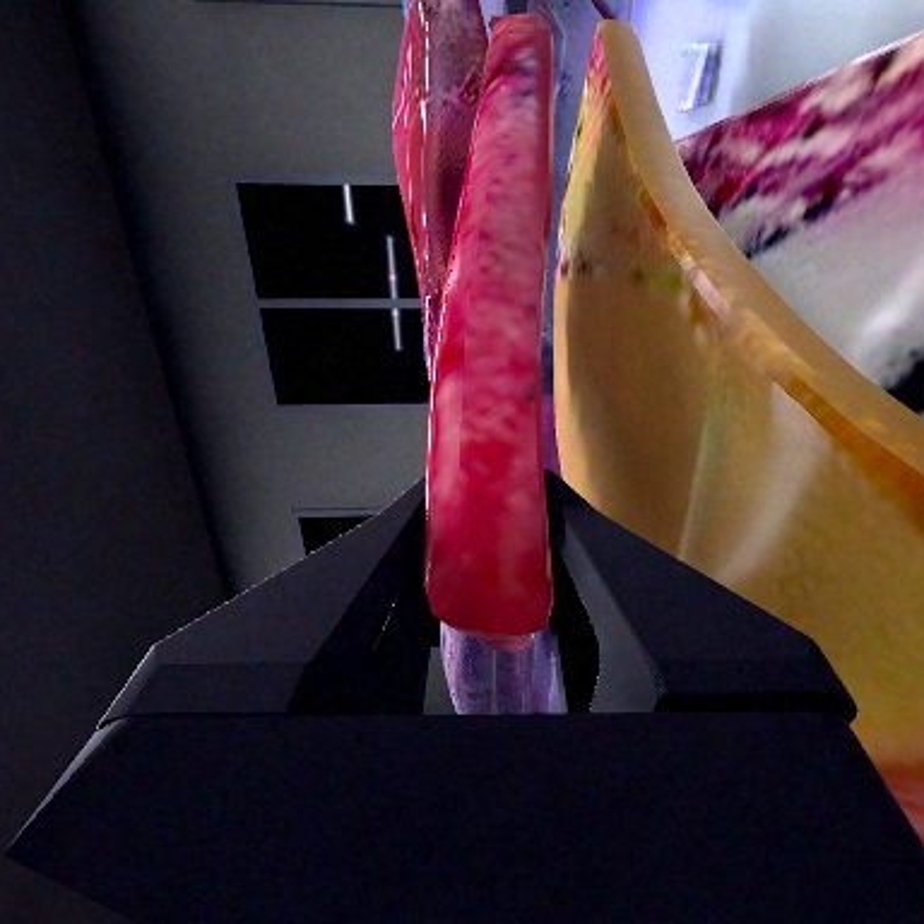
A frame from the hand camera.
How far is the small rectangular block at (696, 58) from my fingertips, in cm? It's 28.4 cm.
